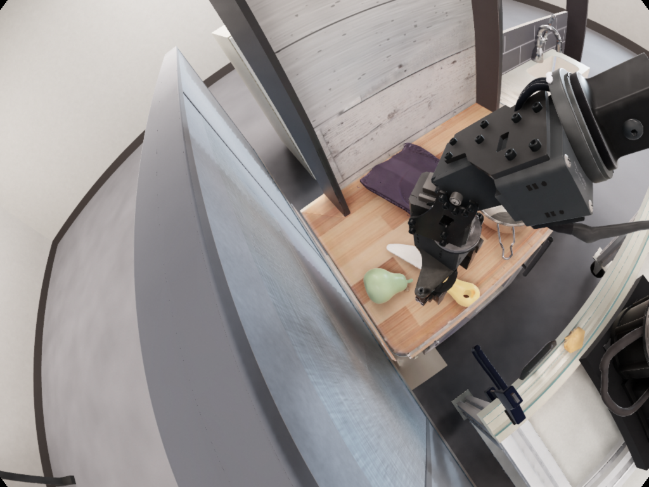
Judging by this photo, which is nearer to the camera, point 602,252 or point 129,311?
point 602,252

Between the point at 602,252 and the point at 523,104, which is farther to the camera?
the point at 602,252

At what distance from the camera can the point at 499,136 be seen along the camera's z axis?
0.093 meters

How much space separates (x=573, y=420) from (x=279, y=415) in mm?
372

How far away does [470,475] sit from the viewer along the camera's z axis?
0.492 metres

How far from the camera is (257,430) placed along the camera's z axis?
80mm

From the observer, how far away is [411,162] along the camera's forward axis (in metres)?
0.378

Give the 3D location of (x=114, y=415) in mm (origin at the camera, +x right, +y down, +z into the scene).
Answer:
(-1137, 931, 973)

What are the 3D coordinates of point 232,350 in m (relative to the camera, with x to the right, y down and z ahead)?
(-0.036, 0.042, 0.098)

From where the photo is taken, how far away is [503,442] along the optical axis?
194 mm

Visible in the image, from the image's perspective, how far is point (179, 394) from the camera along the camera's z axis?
0.315 feet

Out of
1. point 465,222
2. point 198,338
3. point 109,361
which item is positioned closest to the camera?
point 198,338

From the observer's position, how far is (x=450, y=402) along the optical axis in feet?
2.046

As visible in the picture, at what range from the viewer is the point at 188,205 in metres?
0.155

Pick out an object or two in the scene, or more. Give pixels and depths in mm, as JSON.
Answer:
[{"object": "green pear", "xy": [383, 283], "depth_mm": 284}]

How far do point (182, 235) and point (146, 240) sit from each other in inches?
1.59

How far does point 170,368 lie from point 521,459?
33.8 cm

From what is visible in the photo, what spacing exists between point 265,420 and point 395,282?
0.234m
